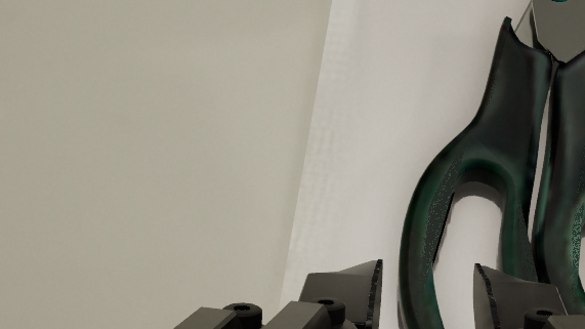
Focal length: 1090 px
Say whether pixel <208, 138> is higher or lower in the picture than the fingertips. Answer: Higher.
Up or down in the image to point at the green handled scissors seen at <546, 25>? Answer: up
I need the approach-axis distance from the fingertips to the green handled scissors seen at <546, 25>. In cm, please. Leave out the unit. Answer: 7.0
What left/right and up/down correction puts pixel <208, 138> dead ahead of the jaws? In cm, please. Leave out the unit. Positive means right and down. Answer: (-5.9, -1.9)
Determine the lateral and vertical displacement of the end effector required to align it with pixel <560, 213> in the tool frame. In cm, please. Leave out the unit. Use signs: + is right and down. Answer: (+3.3, -0.6)
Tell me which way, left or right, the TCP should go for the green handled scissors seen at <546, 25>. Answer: right
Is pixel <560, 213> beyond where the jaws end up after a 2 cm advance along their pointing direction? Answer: Yes.
